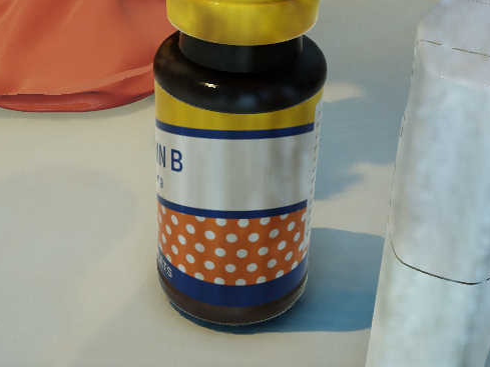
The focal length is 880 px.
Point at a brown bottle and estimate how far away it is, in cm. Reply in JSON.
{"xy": [259, 208], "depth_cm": 23.8}
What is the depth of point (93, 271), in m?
0.284
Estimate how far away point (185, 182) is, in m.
0.239
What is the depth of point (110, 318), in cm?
26.6
